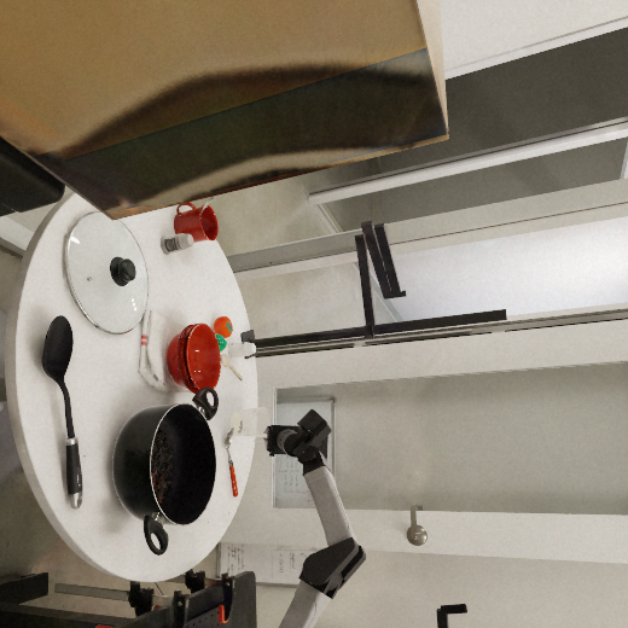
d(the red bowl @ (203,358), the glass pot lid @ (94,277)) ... 0.4 m
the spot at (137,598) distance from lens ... 1.1 m
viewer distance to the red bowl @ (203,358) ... 1.4 m
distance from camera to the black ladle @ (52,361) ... 1.0 m
